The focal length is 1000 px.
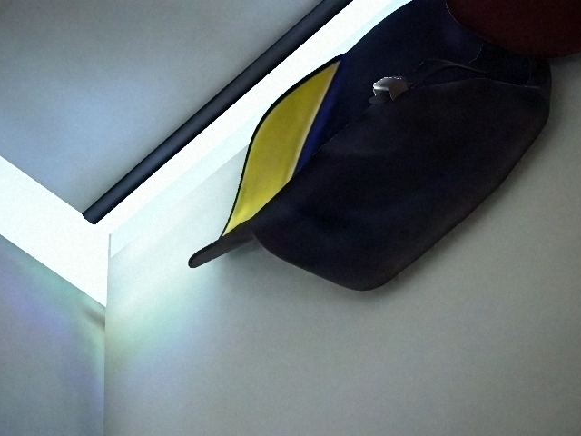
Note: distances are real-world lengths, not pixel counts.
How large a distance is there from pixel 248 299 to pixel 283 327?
0.162 feet

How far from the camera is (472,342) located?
1.598ft

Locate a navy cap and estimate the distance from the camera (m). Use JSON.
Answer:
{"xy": [456, 102], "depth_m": 0.528}

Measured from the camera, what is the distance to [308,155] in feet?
2.161

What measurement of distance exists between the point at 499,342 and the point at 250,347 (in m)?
0.183

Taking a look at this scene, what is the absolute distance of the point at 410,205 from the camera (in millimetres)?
544

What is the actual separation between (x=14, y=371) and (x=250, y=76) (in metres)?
0.262

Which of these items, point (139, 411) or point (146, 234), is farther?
point (146, 234)

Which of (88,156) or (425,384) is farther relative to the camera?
(88,156)

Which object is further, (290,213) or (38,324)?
(38,324)

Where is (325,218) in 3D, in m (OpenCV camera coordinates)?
(0.020, 0.000, 0.563)

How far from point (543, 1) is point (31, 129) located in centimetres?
37.4

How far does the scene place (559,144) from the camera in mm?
523

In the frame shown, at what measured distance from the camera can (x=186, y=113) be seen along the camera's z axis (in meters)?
0.737

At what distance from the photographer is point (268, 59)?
71.6 cm

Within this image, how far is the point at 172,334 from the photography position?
26.58 inches

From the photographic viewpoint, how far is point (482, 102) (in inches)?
20.79

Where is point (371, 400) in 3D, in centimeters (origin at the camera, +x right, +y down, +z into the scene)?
(4.2, 9.3, 51.2)
